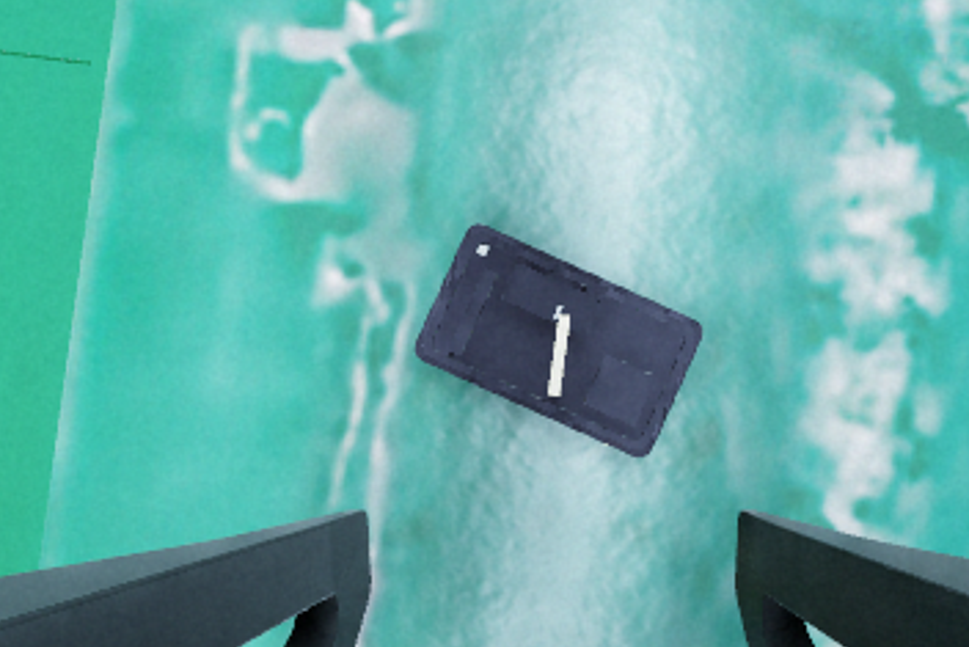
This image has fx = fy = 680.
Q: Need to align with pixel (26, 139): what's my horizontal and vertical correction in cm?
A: Just 15.5 cm left and 7.0 cm up.
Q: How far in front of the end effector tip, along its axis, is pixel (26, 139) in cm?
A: 10.2 cm in the pointing direction.
